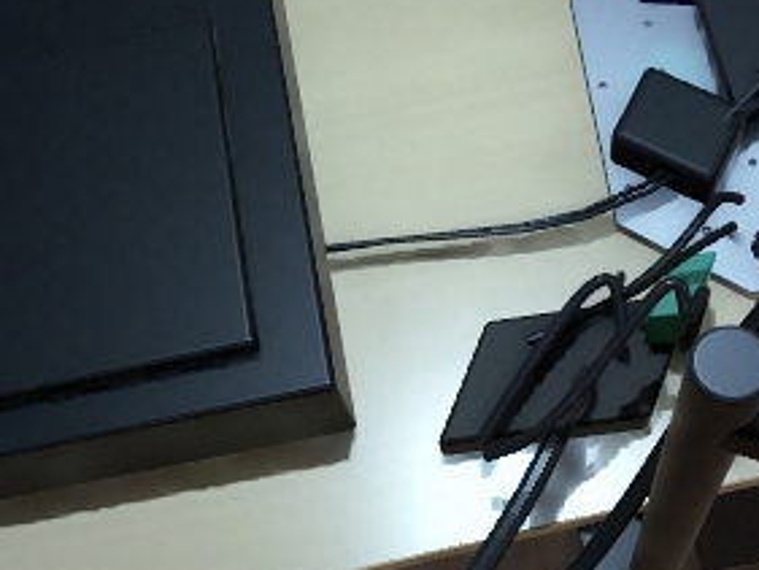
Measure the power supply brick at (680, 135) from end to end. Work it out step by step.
Actual size ≈ 7.3 cm
Opposite edges: (624, 109), (730, 159)
Size in the image = √((730 − 624)² + (159 − 109)²) = 117 px
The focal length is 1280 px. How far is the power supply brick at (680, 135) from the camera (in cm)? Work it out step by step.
Distance from the camera = focal length × actual size ÷ size in the image = 1280 × 7.3 ÷ 117 = 79.9 cm
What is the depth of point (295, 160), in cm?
80.3
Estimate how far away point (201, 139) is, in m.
0.800
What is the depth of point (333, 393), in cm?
74.9
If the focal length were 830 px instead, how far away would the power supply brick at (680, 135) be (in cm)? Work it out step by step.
Distance from the camera = focal length × actual size ÷ size in the image = 830 × 7.3 ÷ 117 = 51.8 cm
